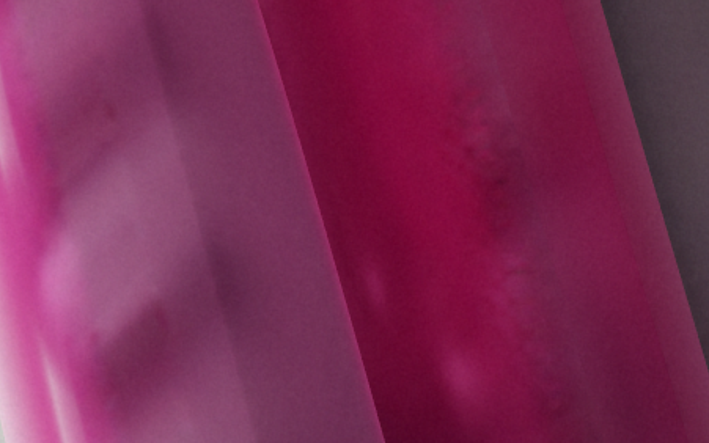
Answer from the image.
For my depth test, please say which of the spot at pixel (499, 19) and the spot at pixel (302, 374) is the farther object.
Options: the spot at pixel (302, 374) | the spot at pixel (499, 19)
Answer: the spot at pixel (499, 19)
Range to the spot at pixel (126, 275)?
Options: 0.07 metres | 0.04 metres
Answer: 0.07 metres
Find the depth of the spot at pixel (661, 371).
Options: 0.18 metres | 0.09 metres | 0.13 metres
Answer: 0.09 metres
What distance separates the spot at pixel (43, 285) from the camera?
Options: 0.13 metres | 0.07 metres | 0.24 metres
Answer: 0.07 metres
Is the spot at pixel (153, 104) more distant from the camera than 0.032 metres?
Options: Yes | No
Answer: Yes
